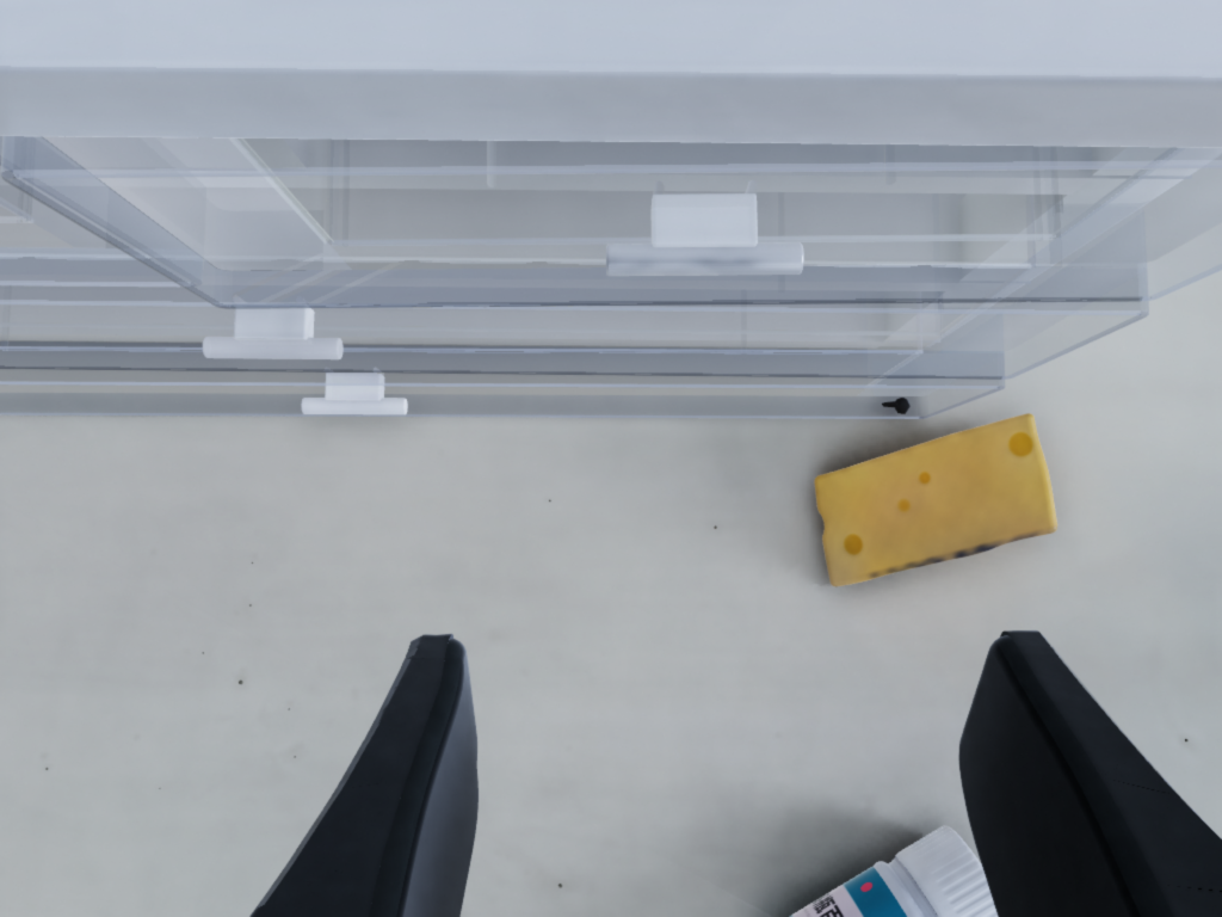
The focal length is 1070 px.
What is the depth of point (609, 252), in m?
0.158
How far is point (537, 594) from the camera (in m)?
0.334
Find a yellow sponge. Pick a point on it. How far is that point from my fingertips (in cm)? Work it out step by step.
Where the fingertips would meet: at (720, 685), depth ≈ 12.5 cm
Yellow sponge: at (899, 491), depth ≈ 31.6 cm
Forward = object depth − fingertip depth = 31.6 − 12.5 = 19.1 cm
Right of the fingertips ≈ 7.2 cm
Down from the fingertips ≈ -1.7 cm
Distance = √(forward² + right² + down²) = √(19.1² + 7.2² + (-1.7)²) = 20.5 cm
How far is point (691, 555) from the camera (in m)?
0.335
